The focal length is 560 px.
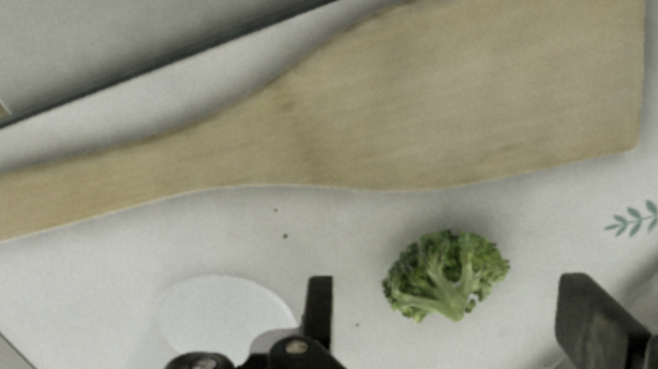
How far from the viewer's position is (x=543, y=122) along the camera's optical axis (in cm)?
16.3

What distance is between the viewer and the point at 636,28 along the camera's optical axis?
14.5 centimetres

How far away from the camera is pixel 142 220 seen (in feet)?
0.636

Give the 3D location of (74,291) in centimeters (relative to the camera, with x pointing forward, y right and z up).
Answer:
(21.3, -9.9, -4.1)

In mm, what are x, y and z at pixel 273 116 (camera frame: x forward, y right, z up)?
(164, -16, 20)

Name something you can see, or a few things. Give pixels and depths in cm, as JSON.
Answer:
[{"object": "wooden spatula", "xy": [382, 119], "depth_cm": 16.4}, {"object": "small broccoli floret", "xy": [466, 267], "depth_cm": 17.8}]

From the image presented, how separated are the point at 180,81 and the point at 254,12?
30 millimetres

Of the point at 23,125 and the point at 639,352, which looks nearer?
the point at 639,352

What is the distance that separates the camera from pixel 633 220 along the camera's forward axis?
192mm

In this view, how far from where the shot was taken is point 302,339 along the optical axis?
0.393 feet

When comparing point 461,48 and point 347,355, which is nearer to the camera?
point 461,48

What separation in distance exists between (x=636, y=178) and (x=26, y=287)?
223 millimetres

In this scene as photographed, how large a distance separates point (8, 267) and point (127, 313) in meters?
0.047

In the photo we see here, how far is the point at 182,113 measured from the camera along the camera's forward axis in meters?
0.171

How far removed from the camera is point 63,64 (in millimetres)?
172

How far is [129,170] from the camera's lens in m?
0.174

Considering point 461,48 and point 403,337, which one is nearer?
point 461,48

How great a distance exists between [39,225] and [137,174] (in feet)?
0.138
